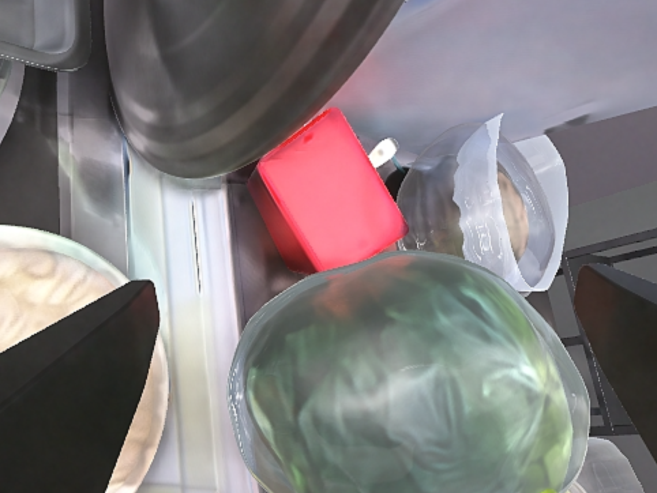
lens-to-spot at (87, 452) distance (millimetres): 85
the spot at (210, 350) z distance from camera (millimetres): 436
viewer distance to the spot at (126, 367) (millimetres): 96
